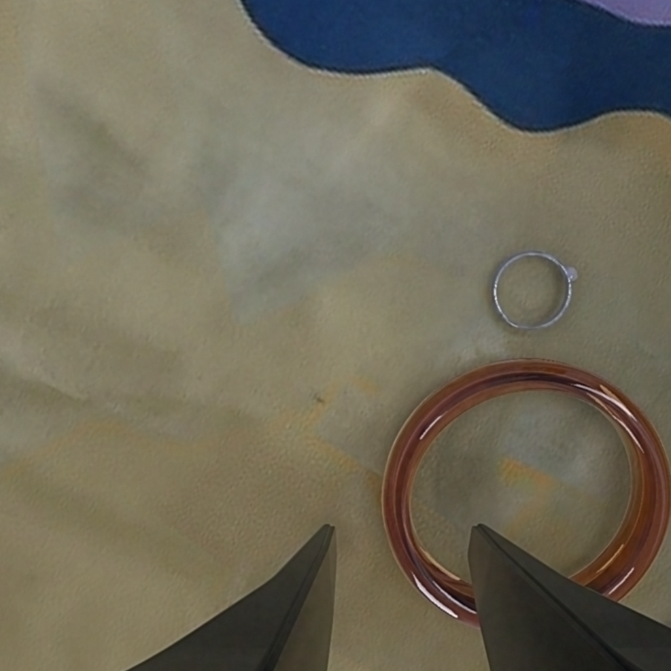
the silver ring @ column 567, row 272 depth from viewpoint (centimeters): 12.8
nearer item, the point at column 527, row 606 vs the reddish-brown bangle @ column 475, row 388: point at column 527, row 606
depth at the point at column 572, row 271 (centimeters): 12.8
the point at column 495, row 544 depth estimate (centimeters): 9.7
viewer distance to the point at column 483, row 578 (centimeters): 10.4
farther from viewpoint the point at column 621, row 617 vs the point at column 324, row 526: point at column 324, row 526
camera range to the point at column 616, row 618 (centimeters): 6.2
the reddish-brown bangle @ column 475, row 388 → the silver ring @ column 567, row 272 length (centimeters): 3.9
